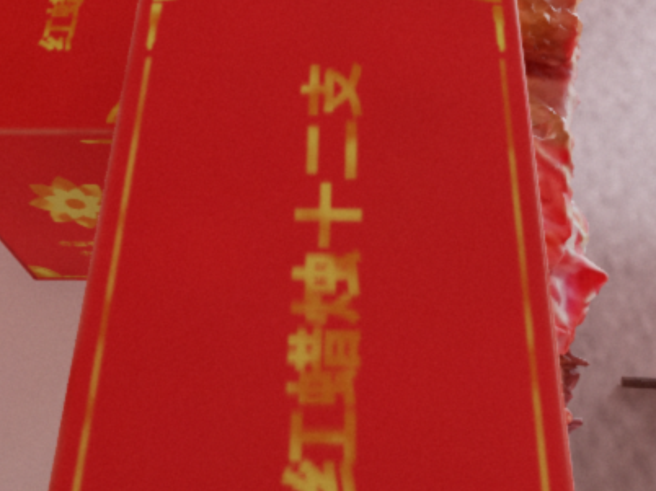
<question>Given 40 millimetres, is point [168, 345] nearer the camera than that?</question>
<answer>no</answer>
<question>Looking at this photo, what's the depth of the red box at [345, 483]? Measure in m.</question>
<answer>0.088 metres.</answer>
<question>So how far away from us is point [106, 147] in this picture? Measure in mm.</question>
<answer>Its depth is about 196 millimetres.</answer>
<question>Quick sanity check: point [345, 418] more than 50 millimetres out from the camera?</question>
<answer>yes</answer>
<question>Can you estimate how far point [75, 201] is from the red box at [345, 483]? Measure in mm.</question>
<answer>I'd say 154 millimetres.</answer>
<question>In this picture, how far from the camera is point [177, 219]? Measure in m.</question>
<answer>Around 0.108 metres.</answer>
